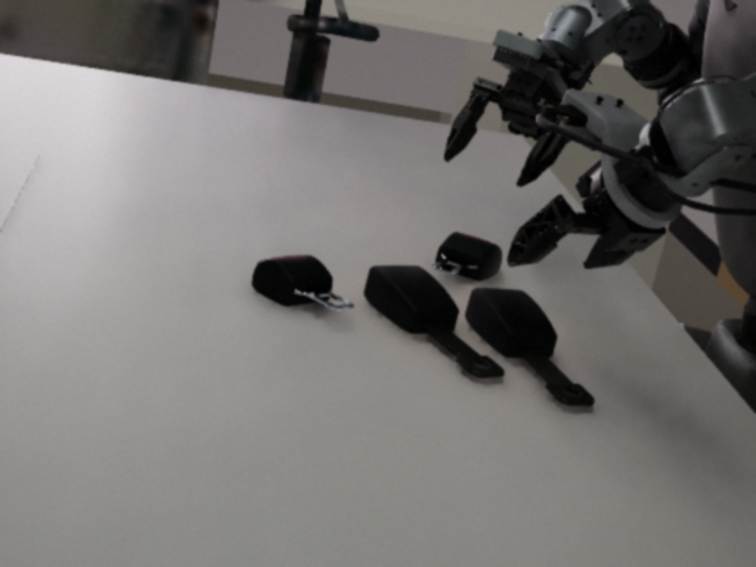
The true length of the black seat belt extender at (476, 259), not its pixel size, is 2.5 inches.
